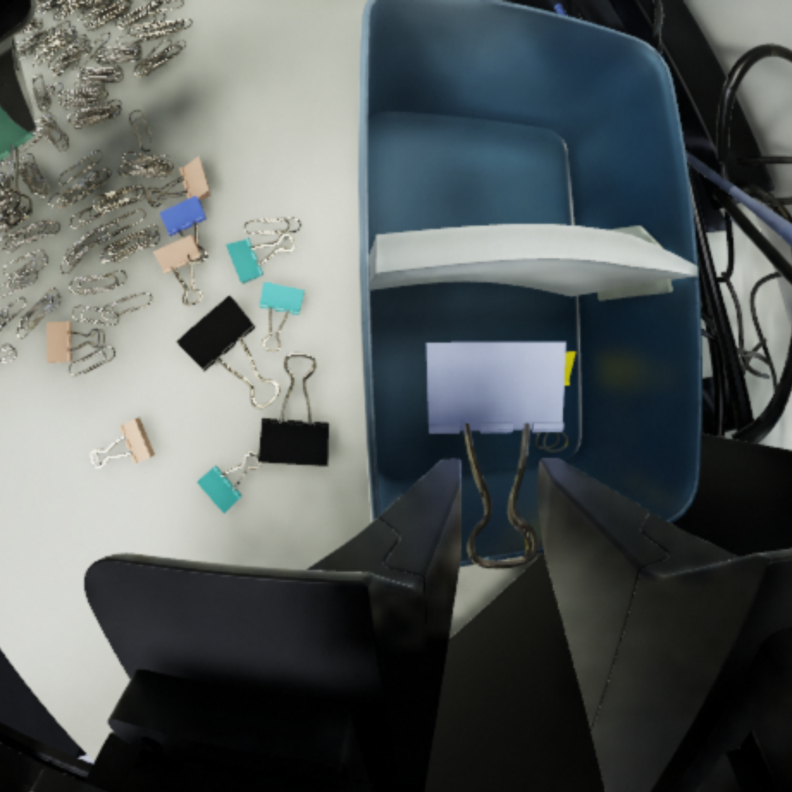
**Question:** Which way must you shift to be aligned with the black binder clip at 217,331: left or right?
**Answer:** Left

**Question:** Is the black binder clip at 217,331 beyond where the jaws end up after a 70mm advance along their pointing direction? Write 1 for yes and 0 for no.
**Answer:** 1

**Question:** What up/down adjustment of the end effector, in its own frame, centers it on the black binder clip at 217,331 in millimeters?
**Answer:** 10mm up

